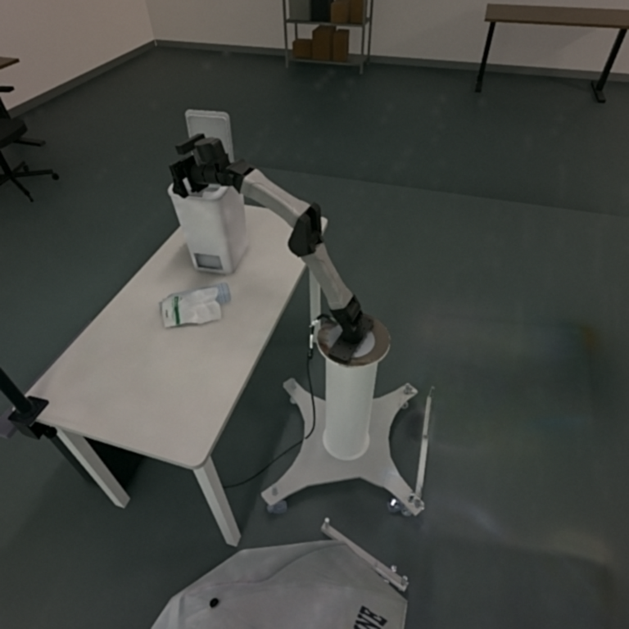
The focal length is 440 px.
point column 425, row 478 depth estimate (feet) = 6
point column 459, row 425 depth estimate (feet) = 7
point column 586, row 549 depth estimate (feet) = 5
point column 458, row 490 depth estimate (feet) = 6
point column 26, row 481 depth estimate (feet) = 6
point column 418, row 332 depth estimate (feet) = 8
